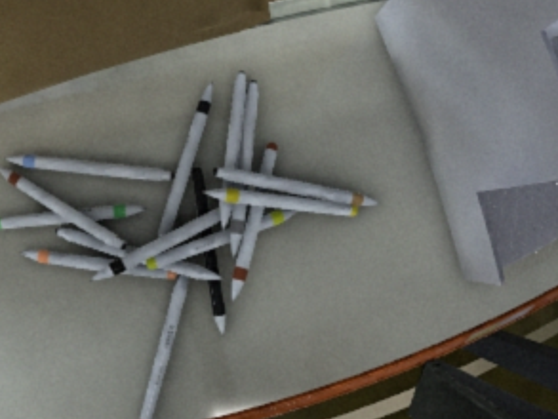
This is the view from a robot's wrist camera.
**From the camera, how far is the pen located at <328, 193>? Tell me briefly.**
38.1 cm from the camera.

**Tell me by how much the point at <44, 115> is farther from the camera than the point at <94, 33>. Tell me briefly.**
The point at <44, 115> is 7.9 cm farther back.

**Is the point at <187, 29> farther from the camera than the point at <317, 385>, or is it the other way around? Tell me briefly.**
The point at <317, 385> is further.

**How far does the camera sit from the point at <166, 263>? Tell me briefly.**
I'd say 35.4 cm.

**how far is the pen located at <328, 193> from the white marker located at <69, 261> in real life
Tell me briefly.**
~20.6 cm

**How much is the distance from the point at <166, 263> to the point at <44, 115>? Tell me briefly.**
Estimated: 15.7 cm.

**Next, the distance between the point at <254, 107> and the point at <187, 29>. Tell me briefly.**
8.4 cm

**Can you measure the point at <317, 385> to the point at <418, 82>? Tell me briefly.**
~25.8 cm

